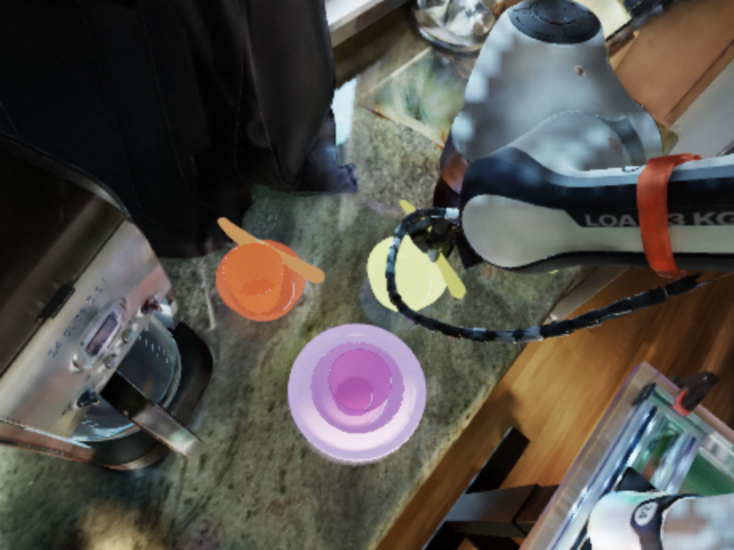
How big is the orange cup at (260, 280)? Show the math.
Actual size: about 9.2 cm
Opposite edges: (238, 247), (276, 304)
Size in pixels = sqrt((276 - 238)^2 + (304 - 247)^2) = 69 px
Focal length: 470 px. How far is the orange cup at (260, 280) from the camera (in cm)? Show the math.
Distance from the camera = focal length * actual size / size in pixels = 470 * 9.2 / 69 = 62.7 cm
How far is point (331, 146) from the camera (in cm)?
81.9
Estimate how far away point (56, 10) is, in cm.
43.0
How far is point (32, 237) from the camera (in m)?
0.307
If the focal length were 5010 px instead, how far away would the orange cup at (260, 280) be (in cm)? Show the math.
Distance from the camera = focal length * actual size / size in pixels = 5010 * 9.2 / 69 = 668.0 cm
